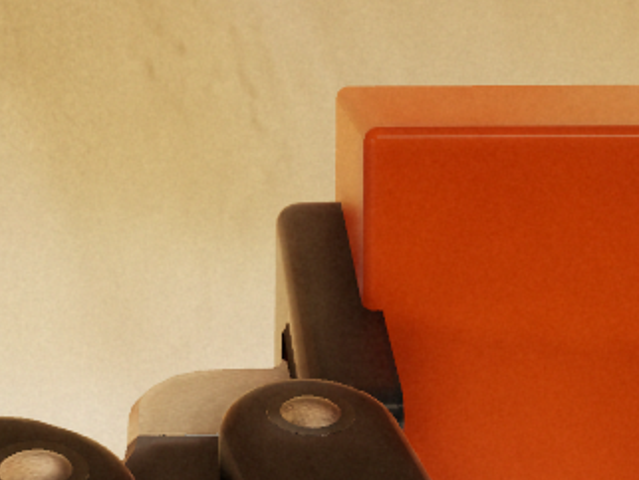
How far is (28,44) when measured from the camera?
31.4 centimetres

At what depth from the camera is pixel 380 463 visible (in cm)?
11.3

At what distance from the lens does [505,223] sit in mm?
138

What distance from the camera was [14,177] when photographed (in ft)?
1.059

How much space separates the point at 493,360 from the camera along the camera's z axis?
141mm

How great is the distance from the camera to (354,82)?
1.056 ft

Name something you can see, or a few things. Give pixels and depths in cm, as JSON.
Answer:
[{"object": "red block", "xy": [600, 399], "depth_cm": 14.2}]

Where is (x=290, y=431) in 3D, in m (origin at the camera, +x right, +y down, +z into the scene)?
(-0.002, 0.012, 0.116)

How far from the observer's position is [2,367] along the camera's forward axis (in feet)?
1.101

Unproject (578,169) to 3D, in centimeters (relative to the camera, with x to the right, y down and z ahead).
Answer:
(2.0, -0.5, 13.8)

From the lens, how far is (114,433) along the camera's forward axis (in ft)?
1.123
